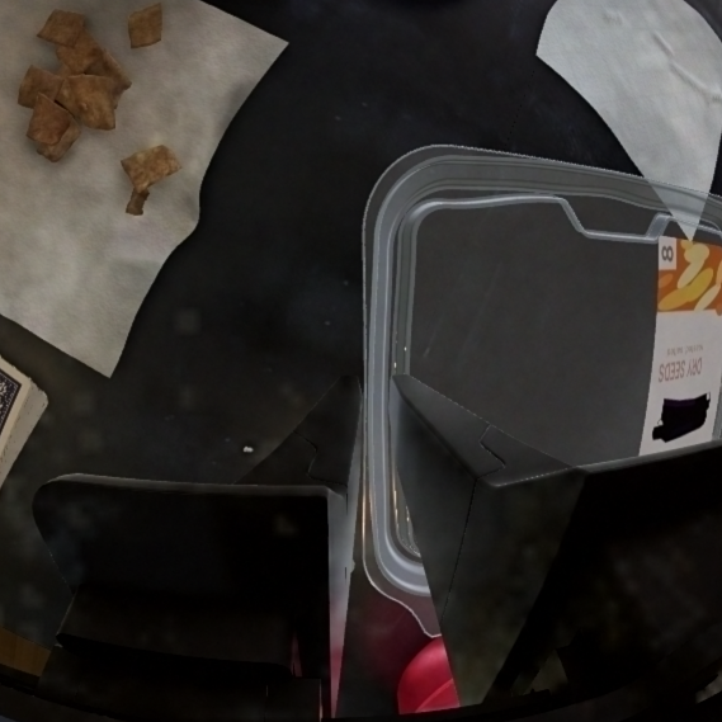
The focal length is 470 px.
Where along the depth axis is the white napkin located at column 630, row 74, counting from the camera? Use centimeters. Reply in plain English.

In this image, the depth of the white napkin located at column 630, row 74 is roughly 22.1 centimetres.

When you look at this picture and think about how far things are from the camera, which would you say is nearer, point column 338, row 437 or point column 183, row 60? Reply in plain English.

Depth-wise, of point column 338, row 437 and point column 183, row 60, the nearer is point column 338, row 437.

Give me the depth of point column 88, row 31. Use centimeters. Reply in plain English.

The estimated depth of point column 88, row 31 from the camera is 14.6 centimetres.

